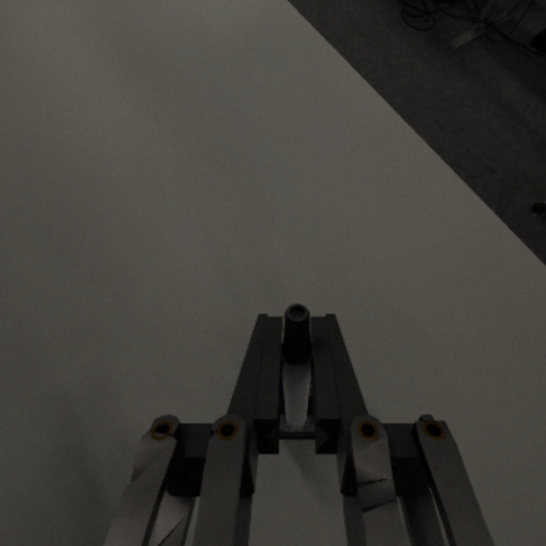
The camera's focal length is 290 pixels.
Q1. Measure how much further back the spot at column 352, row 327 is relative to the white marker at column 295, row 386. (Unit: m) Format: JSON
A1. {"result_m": 0.199}

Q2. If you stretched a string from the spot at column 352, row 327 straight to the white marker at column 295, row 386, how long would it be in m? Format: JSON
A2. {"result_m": 0.218}

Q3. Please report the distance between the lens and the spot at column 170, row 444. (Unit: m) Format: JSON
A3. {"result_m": 0.082}

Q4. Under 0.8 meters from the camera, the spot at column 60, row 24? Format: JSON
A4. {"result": true}

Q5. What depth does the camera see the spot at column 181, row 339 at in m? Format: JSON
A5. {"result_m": 0.357}

